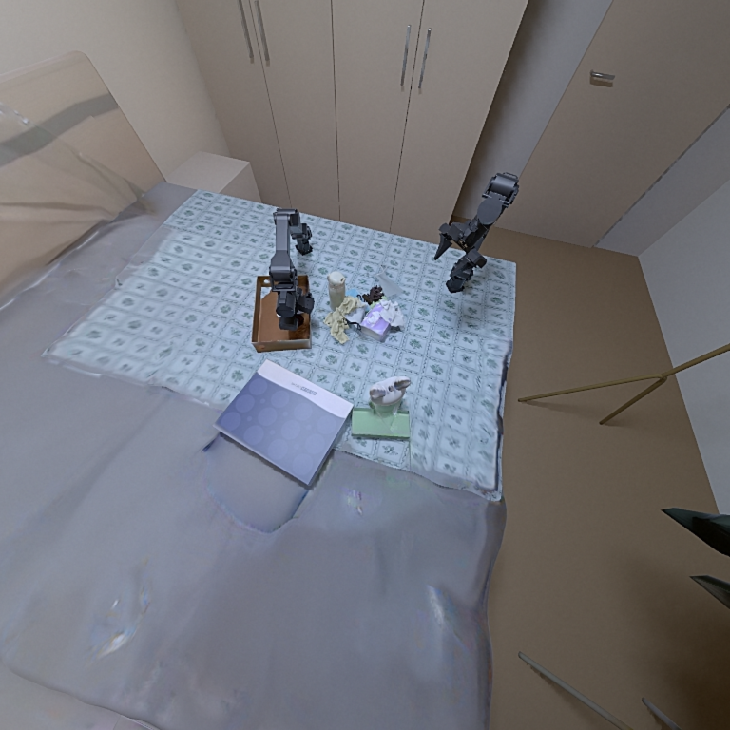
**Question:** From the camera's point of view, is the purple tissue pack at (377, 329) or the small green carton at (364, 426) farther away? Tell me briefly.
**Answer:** My answer is the purple tissue pack.

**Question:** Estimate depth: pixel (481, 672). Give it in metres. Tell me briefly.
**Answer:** The camera is 0.604 m from pixel (481, 672).

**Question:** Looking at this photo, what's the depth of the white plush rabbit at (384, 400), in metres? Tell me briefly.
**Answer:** About 0.784 m.

